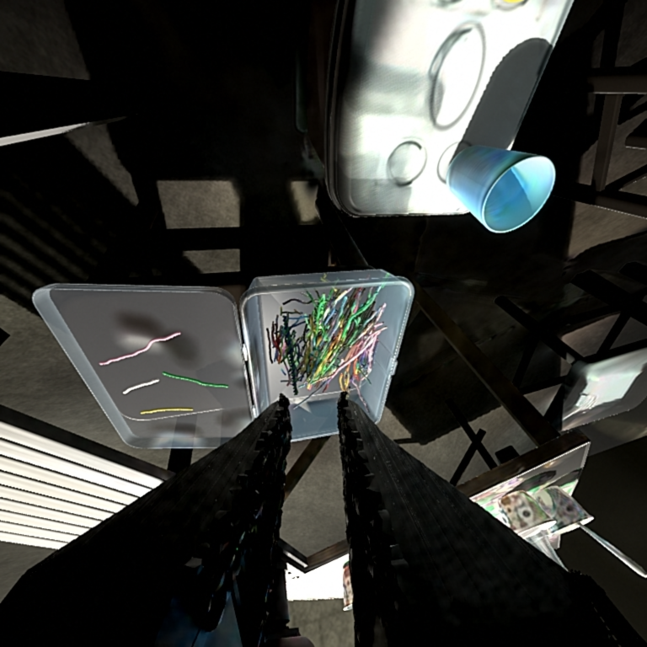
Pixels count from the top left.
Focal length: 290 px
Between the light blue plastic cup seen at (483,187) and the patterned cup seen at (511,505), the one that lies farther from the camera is the patterned cup.
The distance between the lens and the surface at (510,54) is 284 millimeters.
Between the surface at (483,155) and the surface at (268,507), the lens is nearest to the surface at (268,507).
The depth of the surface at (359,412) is 87 millimeters.
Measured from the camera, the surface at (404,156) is 328 millimeters away.
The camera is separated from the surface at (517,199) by 323 millimeters.
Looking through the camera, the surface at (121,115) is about 439 millimeters away.
